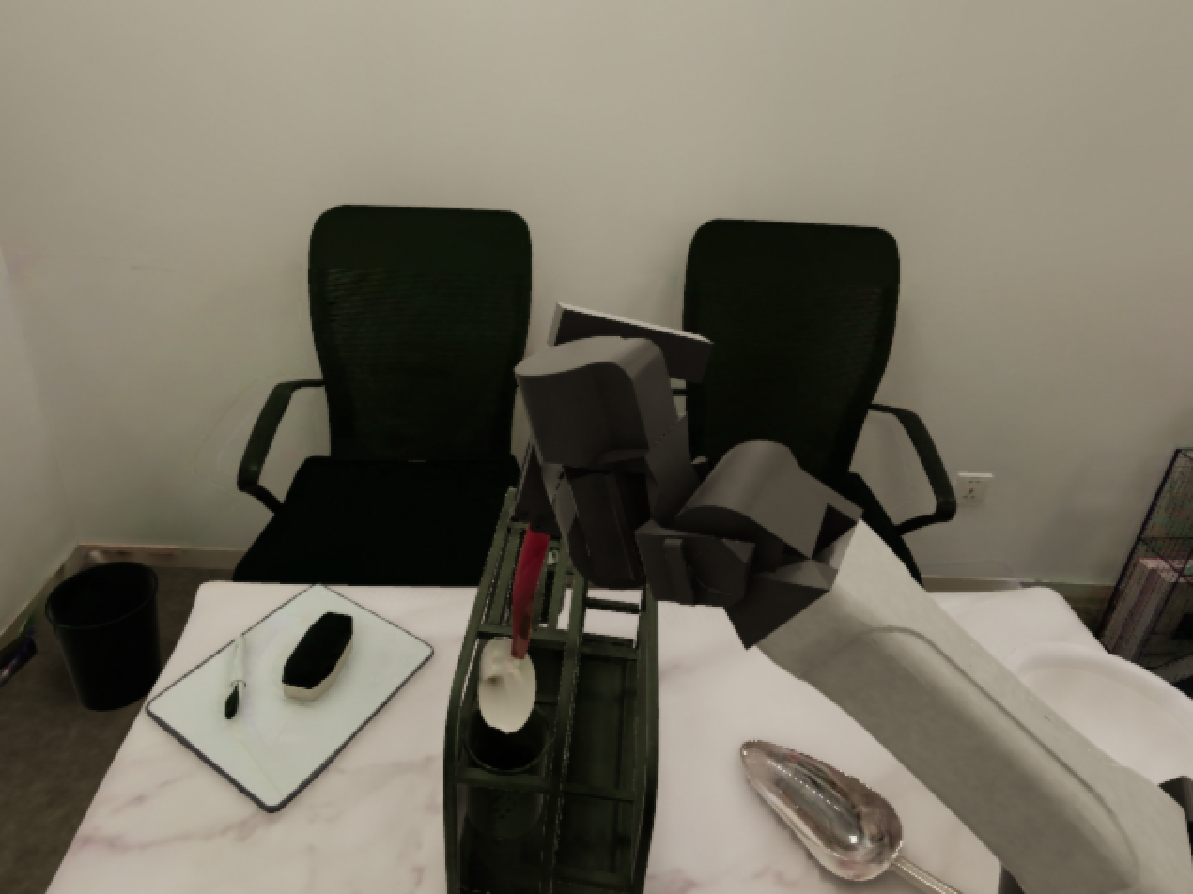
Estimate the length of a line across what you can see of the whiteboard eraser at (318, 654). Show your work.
Physical size: about 11.6 cm
Edge pixels: (296, 700), (339, 614)
Apparent size = sqrt((339 - 296)^2 + (700 - 614)^2) = 96 px
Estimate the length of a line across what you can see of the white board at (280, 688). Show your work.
Physical size: about 25.7 cm
Edge pixels: (208, 765), (360, 605)
Apparent size = sqrt((360 - 208)^2 + (765 - 605)^2) = 221 px
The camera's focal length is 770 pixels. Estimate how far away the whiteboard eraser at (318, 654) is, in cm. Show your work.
Depth = focal length * physical size / apparent size = 770 * 11.6 / 96 = 93.0 cm
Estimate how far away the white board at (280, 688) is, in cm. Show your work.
Depth = focal length * physical size / apparent size = 770 * 25.7 / 221 = 89.5 cm
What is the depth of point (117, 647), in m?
1.61
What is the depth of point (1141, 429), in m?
1.94
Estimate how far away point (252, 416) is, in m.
1.91
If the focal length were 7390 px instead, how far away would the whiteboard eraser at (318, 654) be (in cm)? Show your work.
Depth = focal length * physical size / apparent size = 7390 * 11.6 / 96 = 893.0 cm
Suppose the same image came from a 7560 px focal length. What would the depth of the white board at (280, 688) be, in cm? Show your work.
Depth = focal length * physical size / apparent size = 7560 * 25.7 / 221 = 879.1 cm
